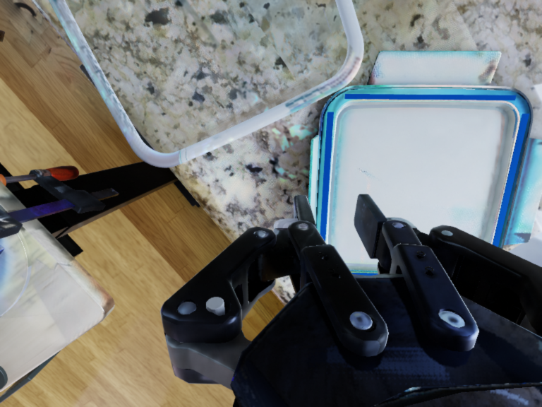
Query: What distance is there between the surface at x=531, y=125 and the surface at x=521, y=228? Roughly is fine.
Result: About 9 cm.
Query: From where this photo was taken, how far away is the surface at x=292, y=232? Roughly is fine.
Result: About 12 cm.
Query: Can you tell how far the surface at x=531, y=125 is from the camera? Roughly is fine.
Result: About 23 cm.
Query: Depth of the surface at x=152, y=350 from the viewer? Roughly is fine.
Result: About 142 cm.
